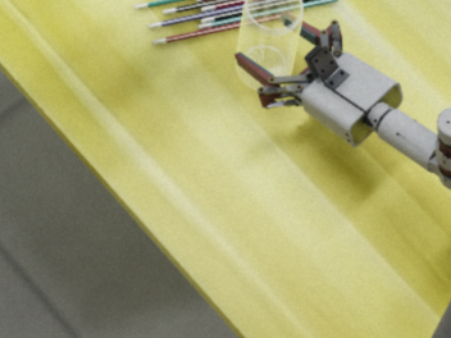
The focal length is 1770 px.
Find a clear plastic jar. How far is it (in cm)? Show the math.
Location: (277, 3)
Edges: (241, 20), (299, 32)
Size in the image = √((299 - 241)² + (32 - 20)²) = 59 px
Real size ≈ 6.9 cm
Depth = focal length · real size / size in the image = 1770 · 6.9 / 59 = 207.0 cm
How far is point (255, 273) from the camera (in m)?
2.091
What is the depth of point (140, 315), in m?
2.821
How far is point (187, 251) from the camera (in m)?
2.100
